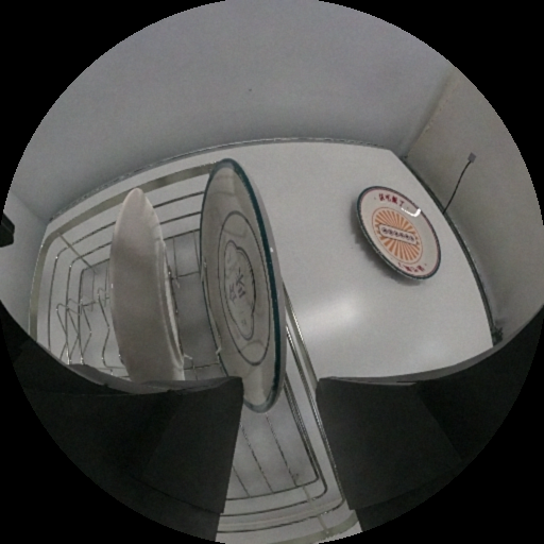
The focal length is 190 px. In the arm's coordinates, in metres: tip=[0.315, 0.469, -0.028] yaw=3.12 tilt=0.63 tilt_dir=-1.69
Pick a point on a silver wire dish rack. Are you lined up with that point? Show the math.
Silver wire dish rack: pixel (176, 177)
Going straight down, the gripper lands at: (277, 376)
Gap right in the picture ≈ -0.105 m
Gap up in the picture ≈ 0.175 m
Picture right, in the arm's axes = (cos(yaw), sin(yaw)) = (cos(3.12), sin(3.12)) = (-1.000, 0.022)
Picture up, in the arm's axes = (-sin(yaw), cos(yaw)) = (-0.022, -1.000)
Move = gap right · picture right + gap up · picture up = -0.105 · (-1.000, 0.022) + 0.175 · (-0.022, -1.000) = (0.101, -0.177) m
Target = tip + move = (0.315, 0.469) + (0.101, -0.177) = (0.416, 0.292) m
Length of the move = √(0.101² + (-0.177)²) = 0.204 m
Lined up (within 0.02 m)? 0.204 ≥ 0.02, so no
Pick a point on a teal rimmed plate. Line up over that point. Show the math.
Teal rimmed plate: pixel (385, 217)
Going straight down, the gripper lands at: (277, 376)
Gap right in the picture ≈ 0.223 m
Gap up in the picture ≈ 0.231 m
Picture right, in the arm's axes = (cos(yaw), sin(yaw)) = (cos(3.12), sin(3.12)) = (-1.000, 0.022)
Picture up, in the arm's axes = (-sin(yaw), cos(yaw)) = (-0.022, -1.000)
Move = gap right · picture right + gap up · picture up = 0.223 · (-1.000, 0.022) + 0.231 · (-0.022, -1.000) = (-0.228, -0.226) m
Target = tip + move = (0.315, 0.469) + (-0.228, -0.226) = (0.087, 0.243) m
Length of the move = √((-0.228)² + (-0.226)²) = 0.321 m
Lined up before the move (within 0.02 m)? 0.321 ≥ 0.02, so no
